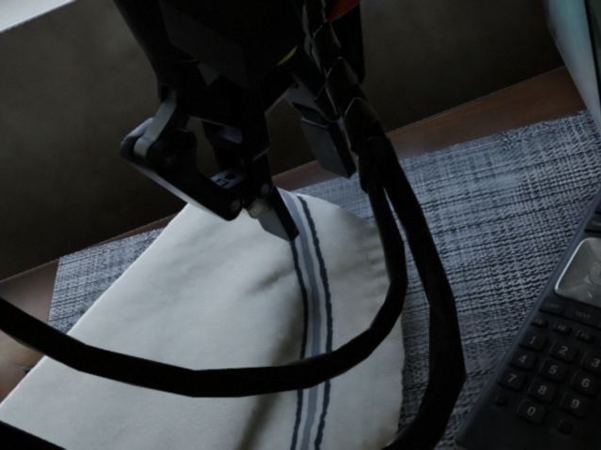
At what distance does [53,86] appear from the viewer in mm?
540

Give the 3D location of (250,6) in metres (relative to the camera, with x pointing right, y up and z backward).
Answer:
(-0.015, 0.065, -0.253)

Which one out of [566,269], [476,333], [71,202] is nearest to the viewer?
[566,269]

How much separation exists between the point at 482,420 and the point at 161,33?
0.649 ft

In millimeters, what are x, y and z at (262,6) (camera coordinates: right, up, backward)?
(-11, 65, -253)

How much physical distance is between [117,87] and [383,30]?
0.175 meters

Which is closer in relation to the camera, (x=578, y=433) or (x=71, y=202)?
(x=578, y=433)

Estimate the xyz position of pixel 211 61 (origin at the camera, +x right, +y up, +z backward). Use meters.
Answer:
(-0.028, 0.051, -0.265)

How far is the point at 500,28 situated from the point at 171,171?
295 mm

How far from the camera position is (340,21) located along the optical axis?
15.98 inches

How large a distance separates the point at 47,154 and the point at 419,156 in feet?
0.850

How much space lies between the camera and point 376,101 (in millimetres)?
588

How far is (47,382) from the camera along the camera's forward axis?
17.86 inches

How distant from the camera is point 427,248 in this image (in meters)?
0.196

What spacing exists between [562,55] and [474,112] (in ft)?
0.192

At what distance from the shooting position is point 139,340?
1.479 ft

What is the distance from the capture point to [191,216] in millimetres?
501

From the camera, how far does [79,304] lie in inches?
19.44

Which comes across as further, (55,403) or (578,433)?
(55,403)

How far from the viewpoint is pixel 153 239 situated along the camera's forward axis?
1.661 feet

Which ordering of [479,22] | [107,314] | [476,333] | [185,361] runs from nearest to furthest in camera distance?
[476,333], [185,361], [107,314], [479,22]

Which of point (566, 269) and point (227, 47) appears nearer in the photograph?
point (227, 47)

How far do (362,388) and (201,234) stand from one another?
0.148 metres
